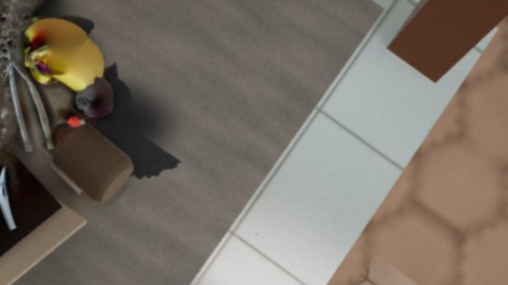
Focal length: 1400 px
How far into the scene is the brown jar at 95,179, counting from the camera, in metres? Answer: 1.76 m
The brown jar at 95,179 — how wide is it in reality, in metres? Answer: 0.07 m
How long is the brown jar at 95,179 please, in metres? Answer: 0.11 m
